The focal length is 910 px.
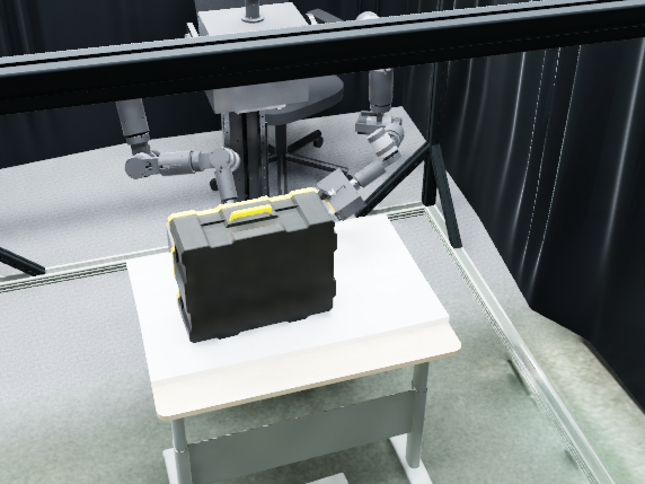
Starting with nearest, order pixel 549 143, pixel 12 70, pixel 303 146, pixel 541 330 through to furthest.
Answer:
1. pixel 12 70
2. pixel 549 143
3. pixel 541 330
4. pixel 303 146

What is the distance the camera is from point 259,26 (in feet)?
8.38

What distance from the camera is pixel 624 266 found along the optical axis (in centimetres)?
304.0

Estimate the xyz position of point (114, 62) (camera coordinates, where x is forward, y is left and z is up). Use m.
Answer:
(1.003, 0.230, 0.199)

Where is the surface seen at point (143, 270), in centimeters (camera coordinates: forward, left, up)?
(261.0, 50.6, -7.8)

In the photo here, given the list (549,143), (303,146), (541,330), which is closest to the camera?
(549,143)

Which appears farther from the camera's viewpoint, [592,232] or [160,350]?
[592,232]

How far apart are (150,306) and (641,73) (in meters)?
1.58

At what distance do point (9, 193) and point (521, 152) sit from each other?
7.321 ft

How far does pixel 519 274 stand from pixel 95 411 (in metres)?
1.64

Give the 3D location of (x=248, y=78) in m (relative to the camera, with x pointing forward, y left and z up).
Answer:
(1.057, 0.086, 0.192)

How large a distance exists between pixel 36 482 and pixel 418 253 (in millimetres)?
1688

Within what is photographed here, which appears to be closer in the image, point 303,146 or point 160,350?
point 160,350

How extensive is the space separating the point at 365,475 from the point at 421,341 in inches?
25.38

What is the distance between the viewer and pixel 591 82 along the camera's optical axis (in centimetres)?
286.0

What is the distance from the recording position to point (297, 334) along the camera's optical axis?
2.40 meters

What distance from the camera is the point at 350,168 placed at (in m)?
4.24

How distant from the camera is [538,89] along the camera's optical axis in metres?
3.26

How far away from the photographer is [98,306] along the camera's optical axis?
136.53 inches

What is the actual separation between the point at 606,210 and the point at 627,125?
0.36 m

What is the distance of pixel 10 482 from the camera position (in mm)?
2835

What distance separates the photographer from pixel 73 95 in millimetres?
1011

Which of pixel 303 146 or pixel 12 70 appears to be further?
pixel 303 146
